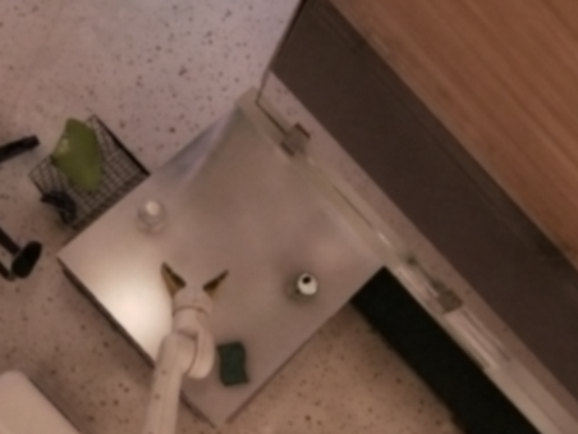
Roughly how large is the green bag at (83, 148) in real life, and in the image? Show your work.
Actual size ≈ 18.3 cm
Opposite edges: (70, 179), (92, 130)
Apparent size = √((92 − 70)² + (179 − 130)²) = 54 px
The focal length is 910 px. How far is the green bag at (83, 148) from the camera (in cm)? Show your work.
Depth = focal length × actual size / apparent size = 910 × 18.3 / 54 = 308.4 cm
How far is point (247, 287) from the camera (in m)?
2.387
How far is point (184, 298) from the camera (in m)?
2.094
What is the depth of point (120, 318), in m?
2.295
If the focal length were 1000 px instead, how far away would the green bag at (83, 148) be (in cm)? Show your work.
Depth = focal length × actual size / apparent size = 1000 × 18.3 / 54 = 338.9 cm
